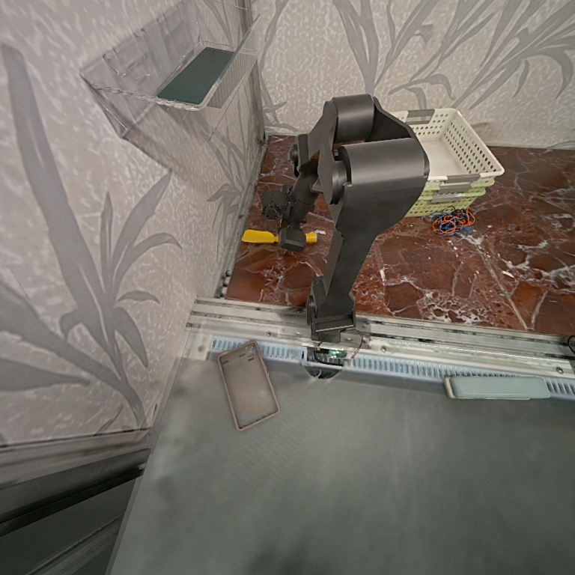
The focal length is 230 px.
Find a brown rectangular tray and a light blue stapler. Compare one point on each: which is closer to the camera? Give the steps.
Brown rectangular tray: at (239, 376), depth ~ 47.6 cm
Light blue stapler: at (524, 385), depth ~ 41.1 cm
Compare the depths: 41.1 < 47.6
Closer: light blue stapler
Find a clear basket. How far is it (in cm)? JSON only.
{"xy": [215, 19], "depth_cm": 44.6}
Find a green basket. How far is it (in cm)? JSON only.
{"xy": [463, 187], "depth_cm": 56.5}
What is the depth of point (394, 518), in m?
0.374
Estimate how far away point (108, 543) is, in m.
0.579
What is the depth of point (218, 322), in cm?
53.5
